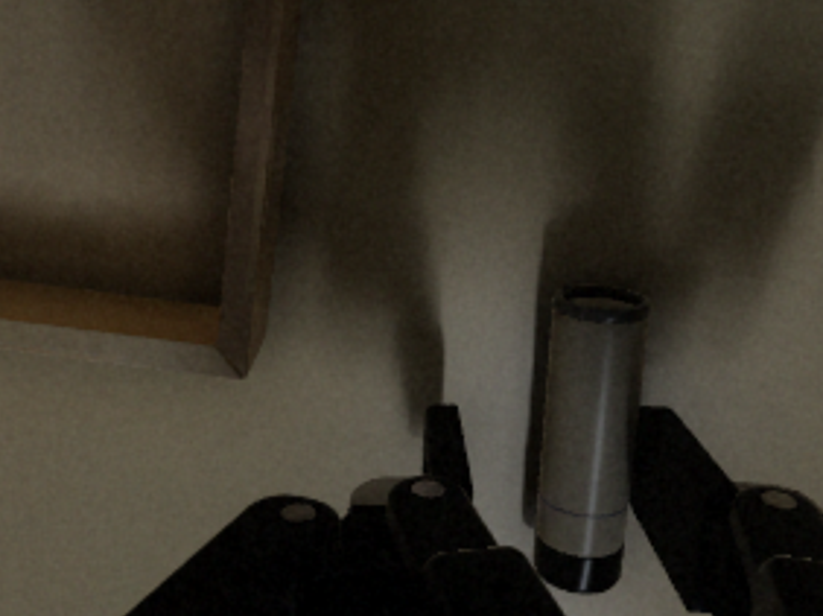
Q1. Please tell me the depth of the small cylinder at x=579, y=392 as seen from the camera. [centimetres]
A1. 15.7 centimetres

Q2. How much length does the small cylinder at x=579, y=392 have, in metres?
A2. 0.061 metres

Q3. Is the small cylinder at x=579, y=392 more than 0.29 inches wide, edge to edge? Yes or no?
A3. yes

